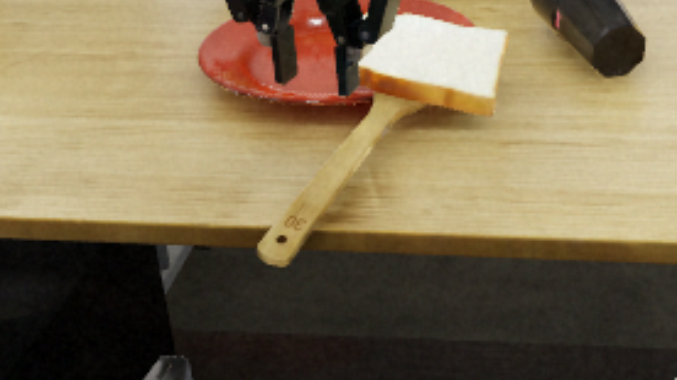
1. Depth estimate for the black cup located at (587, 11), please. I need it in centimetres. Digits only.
88.4
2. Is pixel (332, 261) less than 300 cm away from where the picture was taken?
yes
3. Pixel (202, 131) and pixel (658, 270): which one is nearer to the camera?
pixel (202, 131)
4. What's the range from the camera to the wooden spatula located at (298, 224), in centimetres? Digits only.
70.1
